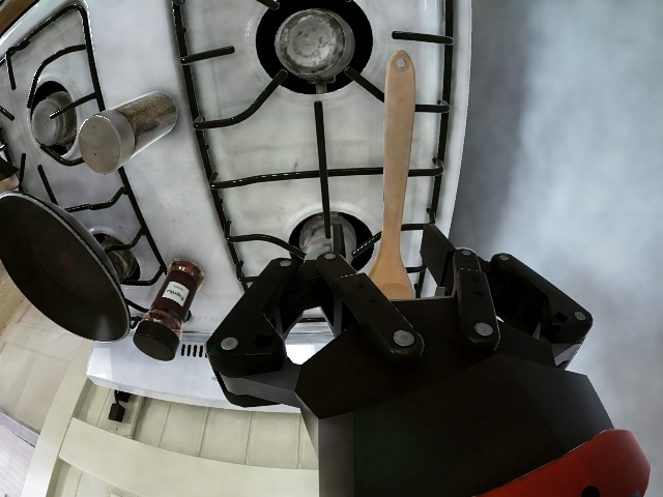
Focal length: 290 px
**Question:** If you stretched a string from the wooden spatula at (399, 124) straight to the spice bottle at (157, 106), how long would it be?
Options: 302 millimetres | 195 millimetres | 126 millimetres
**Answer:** 195 millimetres

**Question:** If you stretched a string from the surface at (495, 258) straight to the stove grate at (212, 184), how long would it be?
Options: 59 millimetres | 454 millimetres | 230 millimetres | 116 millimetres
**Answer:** 230 millimetres

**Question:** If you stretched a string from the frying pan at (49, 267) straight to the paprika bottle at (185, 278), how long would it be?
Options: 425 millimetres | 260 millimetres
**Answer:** 260 millimetres

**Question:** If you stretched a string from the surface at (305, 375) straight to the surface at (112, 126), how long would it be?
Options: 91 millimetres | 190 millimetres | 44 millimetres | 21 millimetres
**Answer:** 190 millimetres

